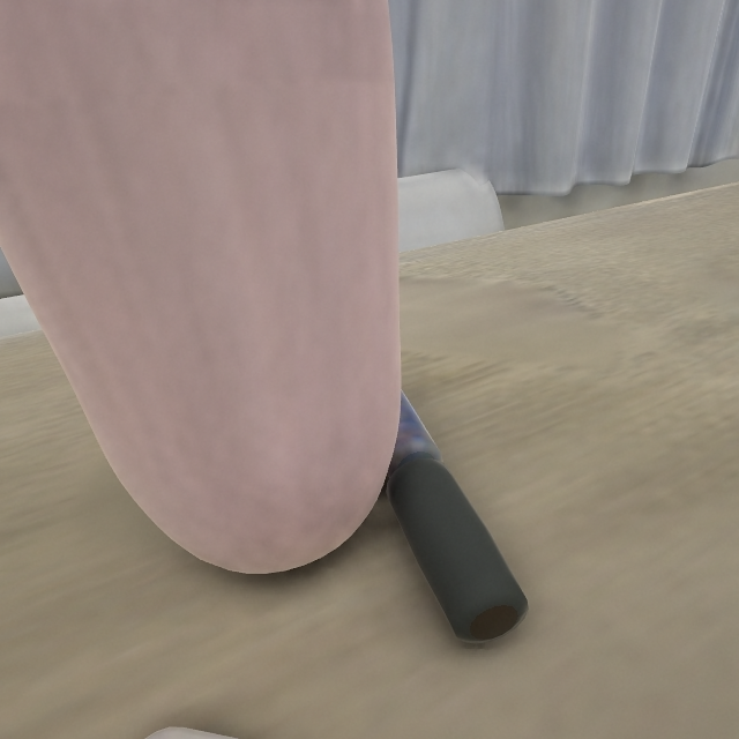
range to point <169, 607> = 0.11 metres
sensor-to-point <694, 665> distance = 0.09 metres
point <310, 43> camera distance = 0.06 metres
